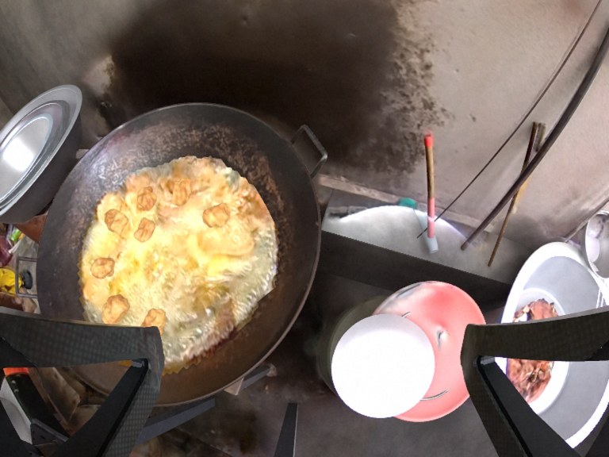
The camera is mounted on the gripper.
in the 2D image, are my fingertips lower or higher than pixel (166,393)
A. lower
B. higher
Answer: B. higher
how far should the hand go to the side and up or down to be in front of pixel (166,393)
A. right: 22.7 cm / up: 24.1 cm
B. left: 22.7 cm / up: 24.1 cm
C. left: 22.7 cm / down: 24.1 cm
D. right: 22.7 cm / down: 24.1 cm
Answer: C. left: 22.7 cm / down: 24.1 cm
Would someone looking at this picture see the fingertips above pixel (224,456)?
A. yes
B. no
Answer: A. yes
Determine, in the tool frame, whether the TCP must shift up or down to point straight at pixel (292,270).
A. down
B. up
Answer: A. down
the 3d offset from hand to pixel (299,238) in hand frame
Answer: Left: 1.2 cm / up: 0.4 cm / forward: 41.6 cm
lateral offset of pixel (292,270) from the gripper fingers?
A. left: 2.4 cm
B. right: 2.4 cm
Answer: A. left: 2.4 cm
